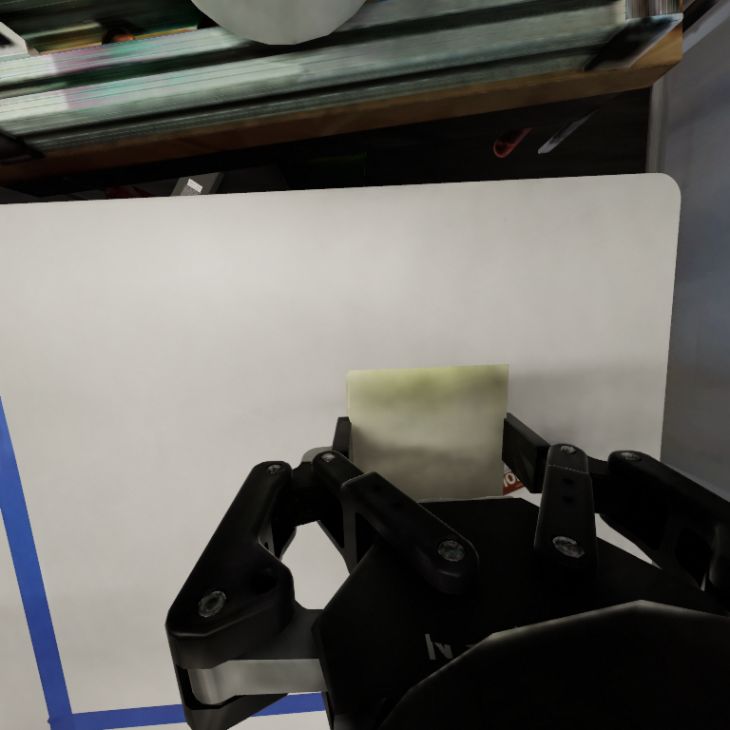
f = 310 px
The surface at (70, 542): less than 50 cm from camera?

Yes

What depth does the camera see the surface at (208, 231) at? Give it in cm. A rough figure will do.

26 cm

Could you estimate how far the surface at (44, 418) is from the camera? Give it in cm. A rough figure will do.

28 cm

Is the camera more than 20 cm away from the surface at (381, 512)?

No

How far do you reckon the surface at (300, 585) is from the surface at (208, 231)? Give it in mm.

343 mm

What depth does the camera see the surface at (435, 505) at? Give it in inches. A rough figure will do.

4 in

